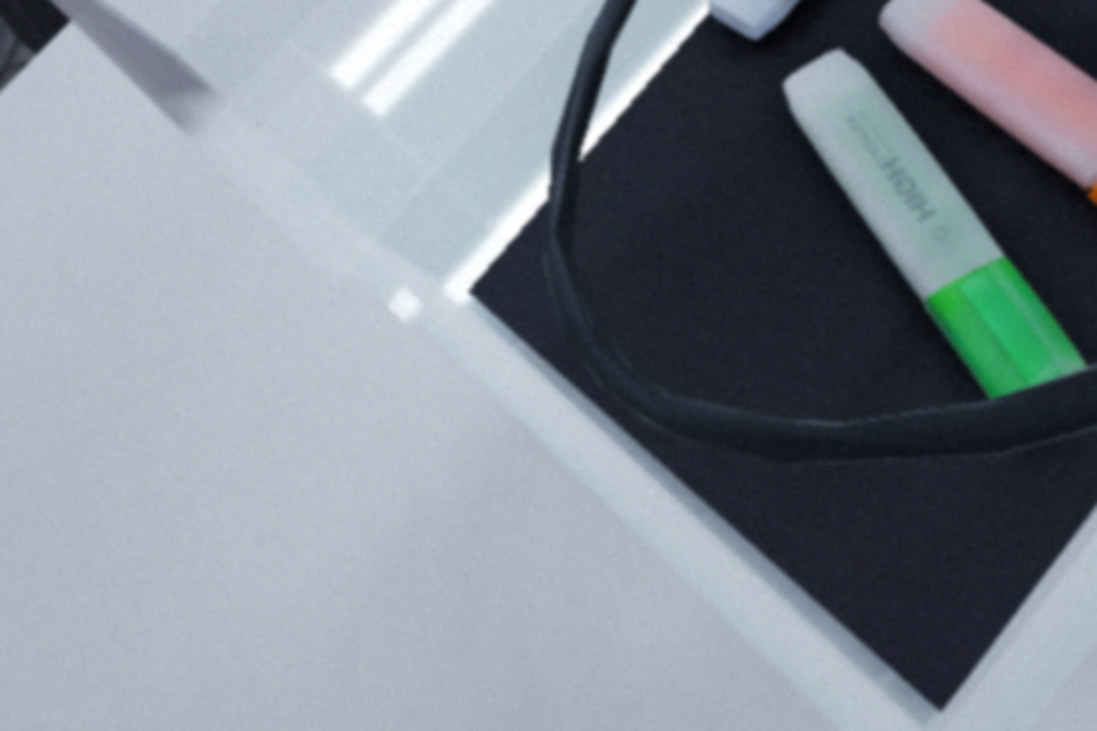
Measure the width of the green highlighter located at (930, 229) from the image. approx. 2.5 centimeters
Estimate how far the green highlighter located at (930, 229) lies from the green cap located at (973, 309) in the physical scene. approx. 2.5 centimeters
